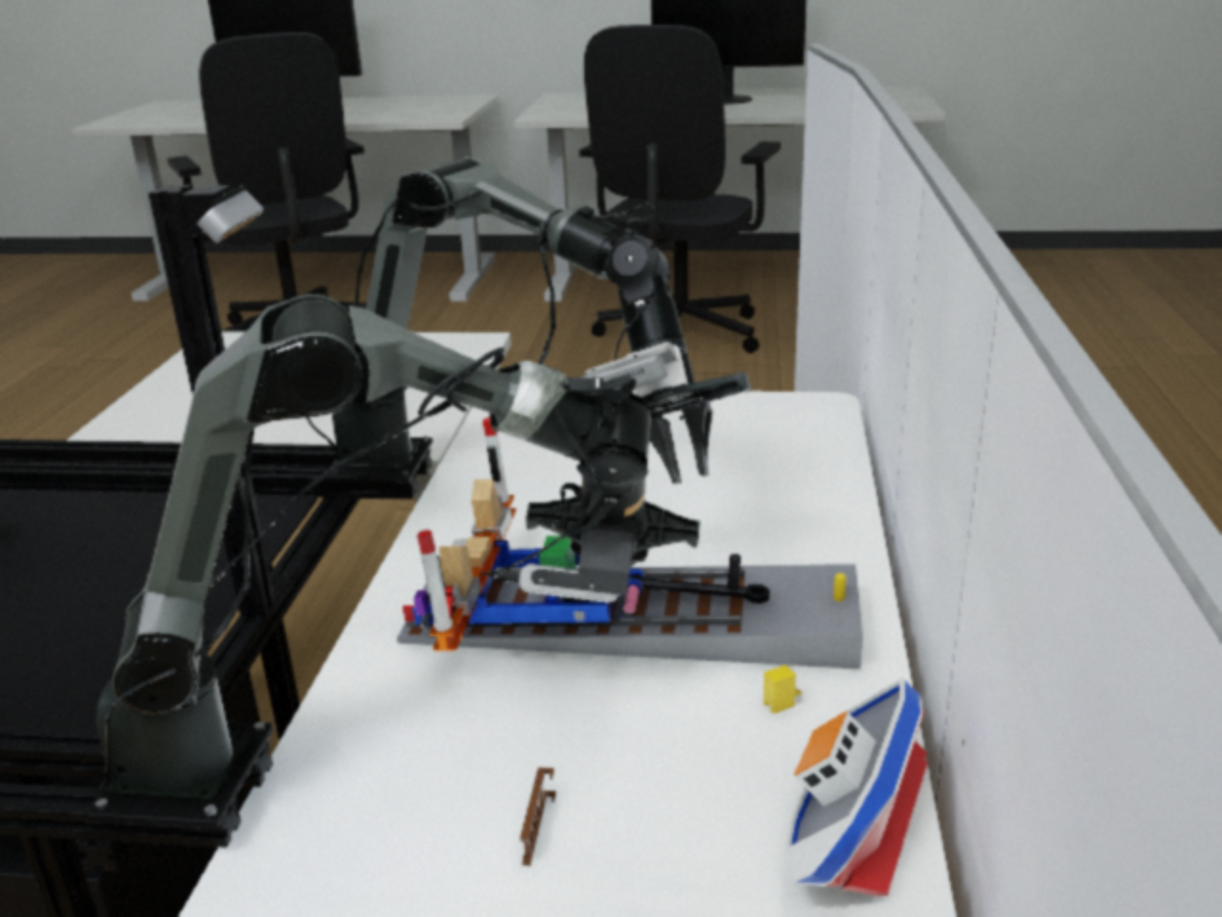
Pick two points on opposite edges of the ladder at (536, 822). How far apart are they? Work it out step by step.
True size ≈ 8.7 cm
Endpoints: (525, 865), (550, 768)
Size in the image = √((550 − 525)² + (865 − 768)²) = 100 px
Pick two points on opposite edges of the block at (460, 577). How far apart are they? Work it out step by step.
True size ≈ 6.6 cm
Endpoints: (448, 546), (471, 607)
Size in the image = √((471 − 448)² + (607 − 546)²) = 65 px
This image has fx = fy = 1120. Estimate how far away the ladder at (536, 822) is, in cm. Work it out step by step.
Distance from the camera = focal length × true size ÷ size in the image = 1120 × 8.7 ÷ 100 = 97.4 cm
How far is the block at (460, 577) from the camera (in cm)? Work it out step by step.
Distance from the camera = focal length × true size ÷ size in the image = 1120 × 6.6 ÷ 65 = 113.7 cm
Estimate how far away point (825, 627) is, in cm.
112.7
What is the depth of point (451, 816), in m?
0.96
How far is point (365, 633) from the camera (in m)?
1.22
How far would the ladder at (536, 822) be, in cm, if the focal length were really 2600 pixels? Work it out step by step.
Distance from the camera = focal length × true size ÷ size in the image = 2600 × 8.7 ÷ 100 = 226.2 cm
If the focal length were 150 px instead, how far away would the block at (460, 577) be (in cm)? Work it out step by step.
Distance from the camera = focal length × true size ÷ size in the image = 150 × 6.6 ÷ 65 = 15.2 cm
